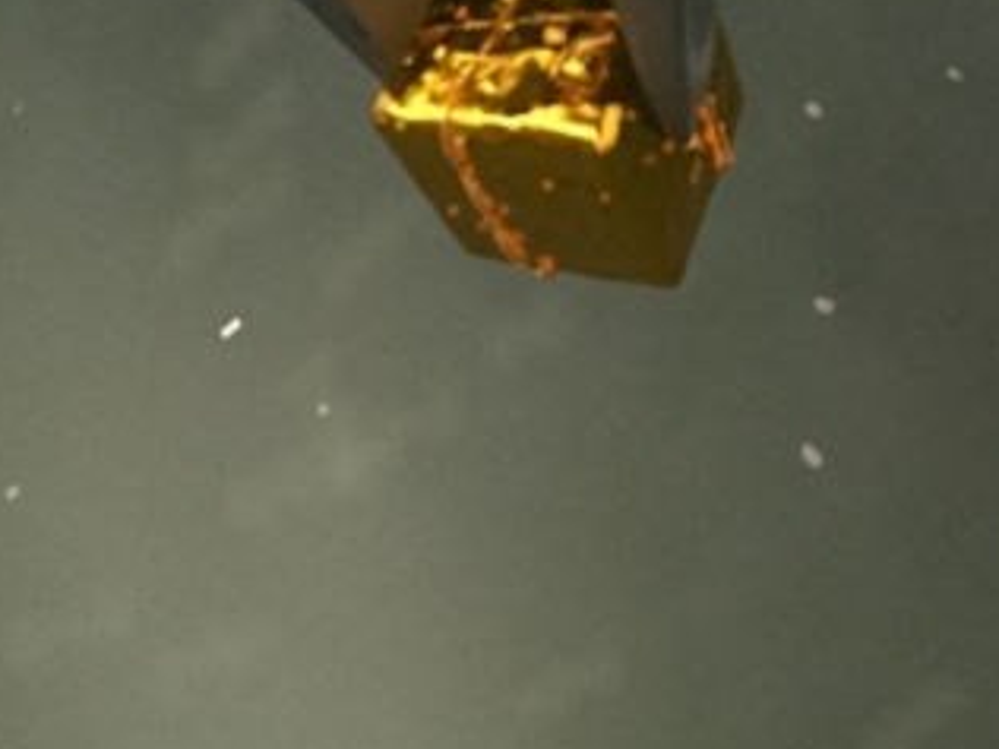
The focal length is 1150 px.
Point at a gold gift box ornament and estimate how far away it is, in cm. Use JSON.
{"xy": [542, 52], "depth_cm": 12.9}
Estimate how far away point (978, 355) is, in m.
0.205
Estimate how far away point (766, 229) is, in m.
0.233
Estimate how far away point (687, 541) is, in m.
0.204
